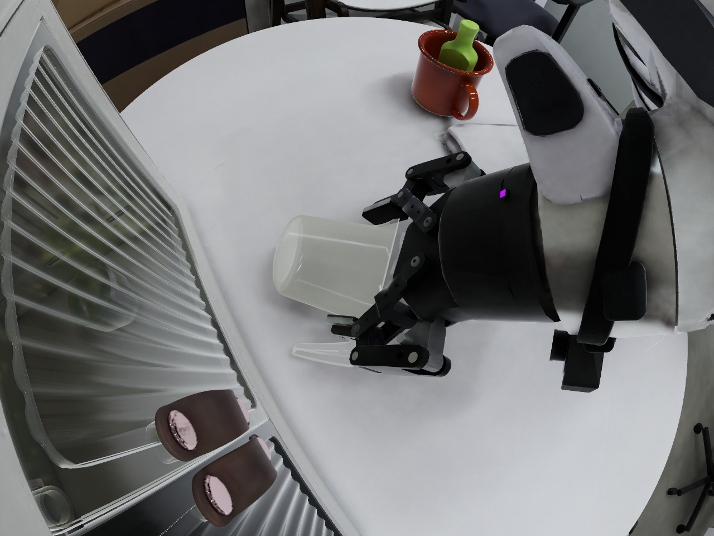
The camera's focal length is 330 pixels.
### distance from camera to the translucent container at (338, 267)?
Approx. 0.229 metres

### I want to know how far the spot at pixel (656, 307) is from the camera.
Approx. 0.074 metres

### How far is the red mug at (456, 84) from me, looking through this camera?
Approx. 0.318 metres

### Guess how far the spot at pixel (466, 170) is from the lens.
Approx. 0.192 metres

### If I'm looking through this camera, how far away is the spot at pixel (626, 124)?
Approx. 0.074 metres

### Estimate the real-world distance between the spot at pixel (392, 110) and the spot at pixel (576, 397).
Approx. 0.391 metres

### Tell me the distance from the viewpoint to the spot at pixel (346, 143).
Approx. 0.351 metres

